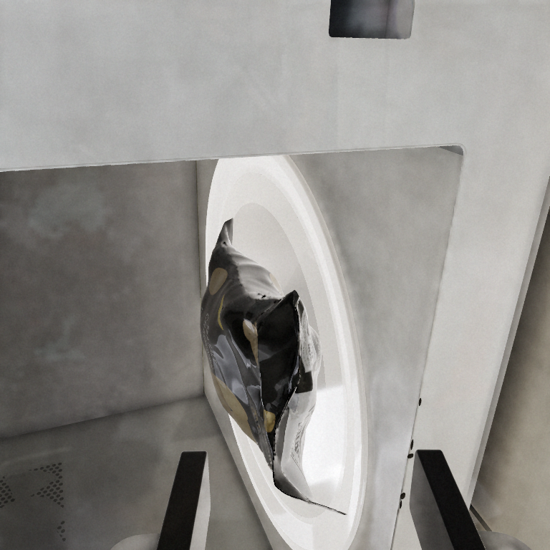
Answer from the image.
Does the spot at (213, 362) sit on the left-hand side of the gripper in this picture? Return a boolean.

true

In a straight line, how far is the black packet near (275, 345) from the fingertips in inches?

Around 2.7 inches, I'd say.

How far past the fingertips, in the pointing direction, is the spot at (11, 484) in inches?

Roughly 9.9 inches.

Work out how far the gripper fingertips are from the spot at (191, 294). (in inches)

Roughly 15.5 inches.

